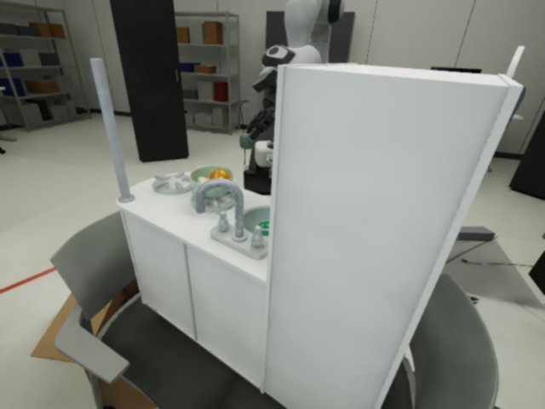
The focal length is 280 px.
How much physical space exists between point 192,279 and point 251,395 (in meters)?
0.363

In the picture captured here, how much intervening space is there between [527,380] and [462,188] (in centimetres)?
160.7

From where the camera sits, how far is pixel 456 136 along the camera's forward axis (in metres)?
0.294

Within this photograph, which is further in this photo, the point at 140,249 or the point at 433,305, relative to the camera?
the point at 140,249

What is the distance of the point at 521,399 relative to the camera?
48.19 inches

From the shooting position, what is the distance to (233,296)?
0.642m

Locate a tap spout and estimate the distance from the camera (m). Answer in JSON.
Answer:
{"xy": [207, 188], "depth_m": 0.571}

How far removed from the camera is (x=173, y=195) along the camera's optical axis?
0.848m

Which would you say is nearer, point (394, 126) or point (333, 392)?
point (394, 126)

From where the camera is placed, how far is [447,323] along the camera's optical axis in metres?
0.672

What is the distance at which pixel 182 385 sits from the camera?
2.562 feet

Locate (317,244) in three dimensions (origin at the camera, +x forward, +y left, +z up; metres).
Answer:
(0.452, -0.071, -0.065)

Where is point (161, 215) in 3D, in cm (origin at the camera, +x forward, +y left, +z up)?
(74.8, 29.4, -2.8)

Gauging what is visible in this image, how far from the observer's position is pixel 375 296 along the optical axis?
1.403 ft

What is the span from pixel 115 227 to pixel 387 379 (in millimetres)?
863

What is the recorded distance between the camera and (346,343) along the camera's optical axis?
0.500 m

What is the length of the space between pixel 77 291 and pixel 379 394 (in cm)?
74.8

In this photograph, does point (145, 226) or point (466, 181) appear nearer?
point (466, 181)
